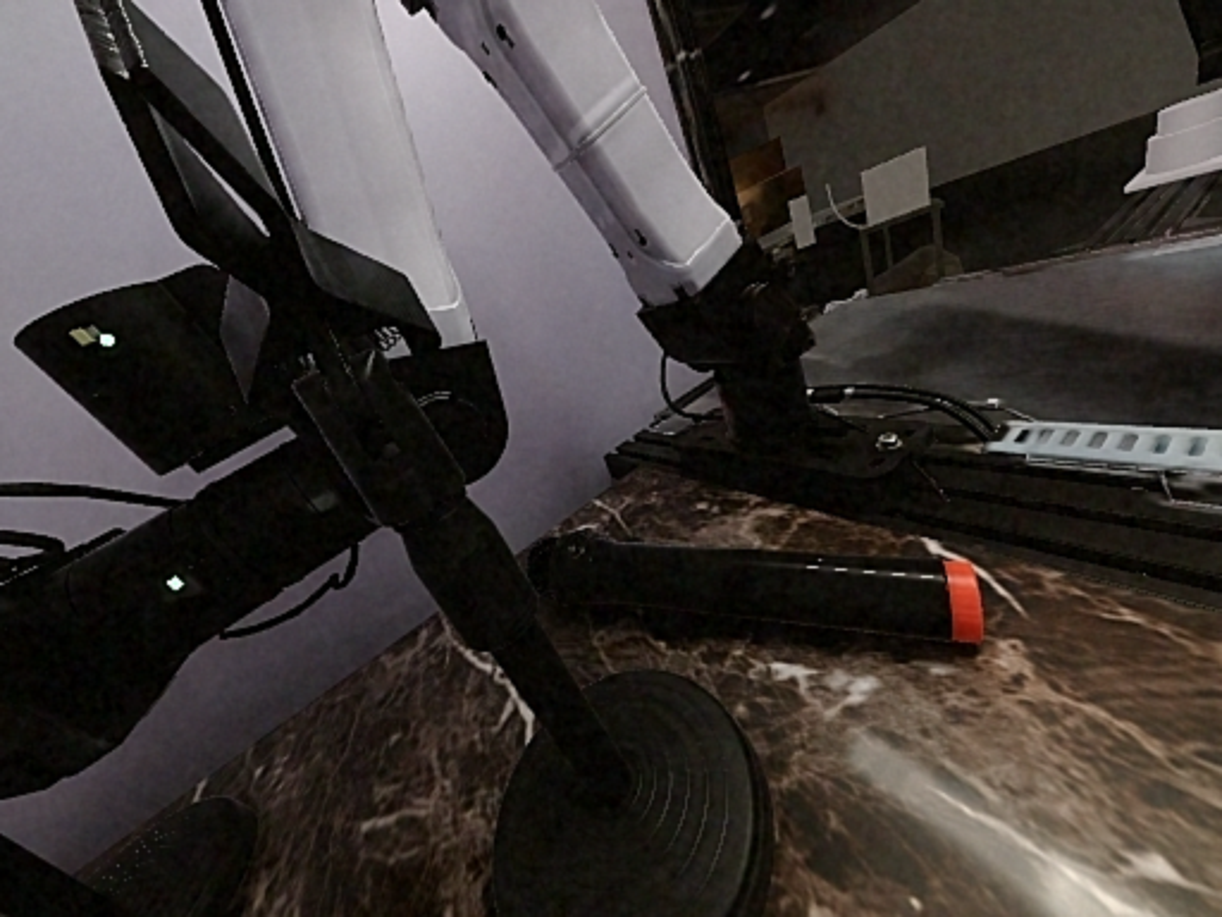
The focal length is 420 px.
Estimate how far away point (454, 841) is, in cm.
18.8
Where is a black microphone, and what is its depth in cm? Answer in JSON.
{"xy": [846, 595], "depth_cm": 18.6}
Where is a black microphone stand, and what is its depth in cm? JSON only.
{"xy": [600, 825], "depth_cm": 15.3}
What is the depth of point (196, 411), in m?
0.16
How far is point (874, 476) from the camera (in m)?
0.25
